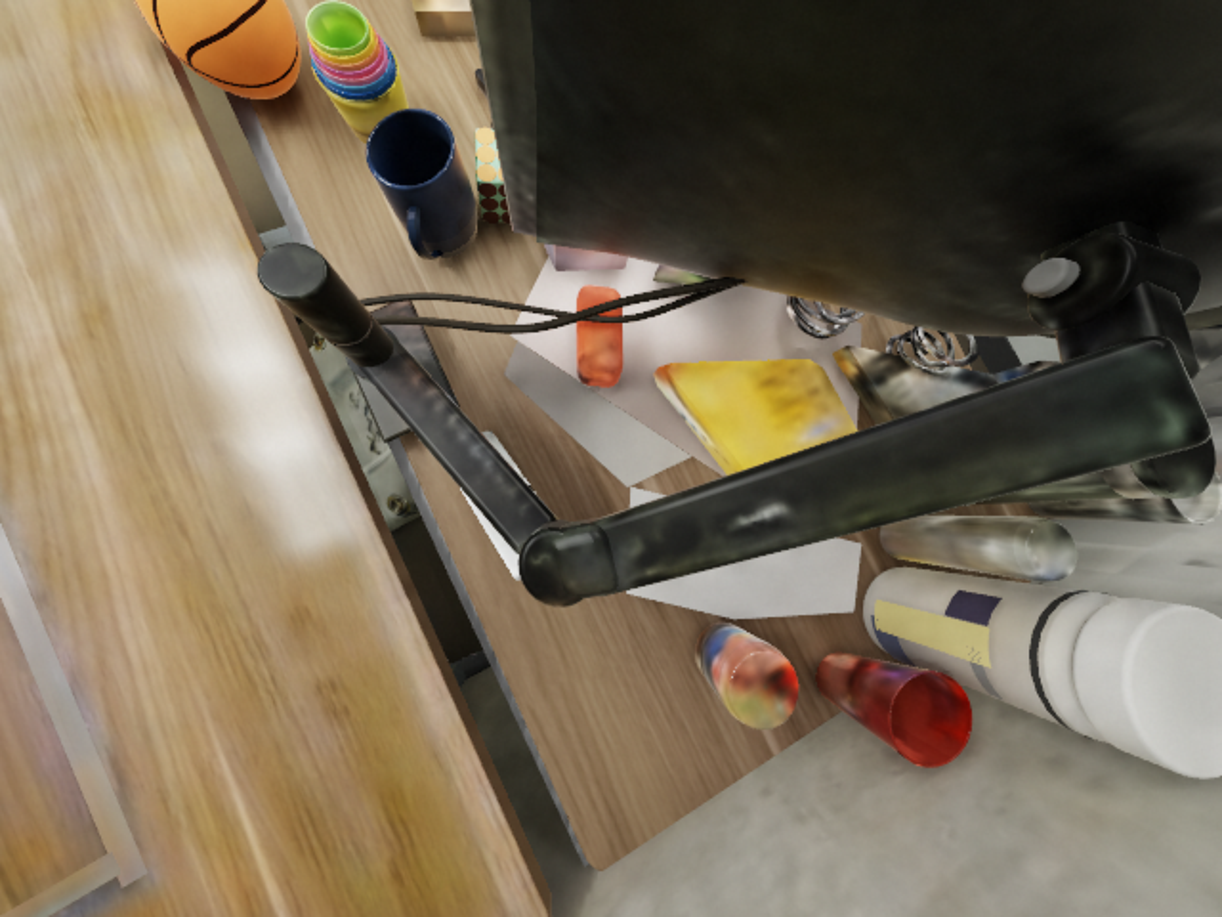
Taking depth into account, what's the distance between the dark blue mug located at <442, 214> and the red cup located at <934, 726> (mm)? -> roughly 681 mm
the red cup located at <934, 726> how wide
Answer in mm. -> roughly 76 mm
Find the depth of the dark blue mug located at <442, 214>. Answer in mm. -> roughly 372 mm
Find the true width of the dark blue mug located at <442, 214>. Answer in mm. -> roughly 78 mm
